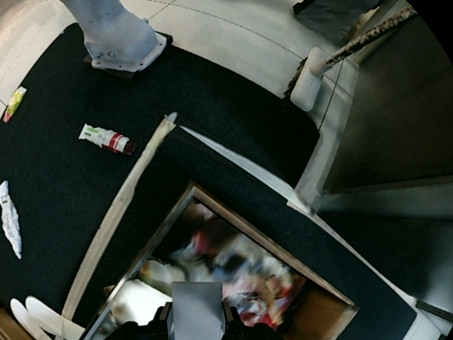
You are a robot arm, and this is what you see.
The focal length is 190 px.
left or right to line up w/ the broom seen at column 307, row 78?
right
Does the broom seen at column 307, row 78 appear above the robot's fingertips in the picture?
yes
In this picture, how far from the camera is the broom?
about 12.2 inches
